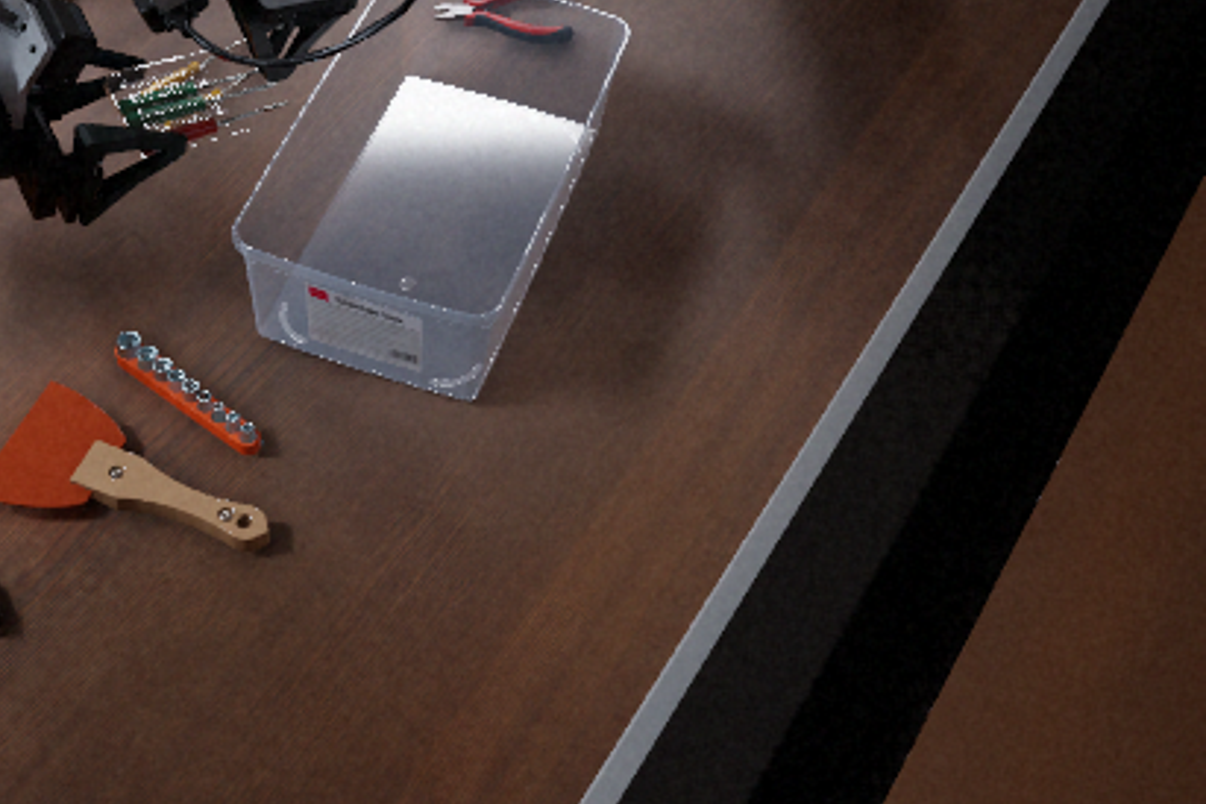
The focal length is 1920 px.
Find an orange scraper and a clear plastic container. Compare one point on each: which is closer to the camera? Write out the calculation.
Orange scraper: pixel (71, 462), depth: about 121.2 cm
Clear plastic container: pixel (341, 262), depth: about 134.6 cm
Comparison: 121.2 < 134.6
Answer: orange scraper
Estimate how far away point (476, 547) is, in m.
1.20
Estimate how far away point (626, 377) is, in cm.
129.7
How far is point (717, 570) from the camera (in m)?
1.20
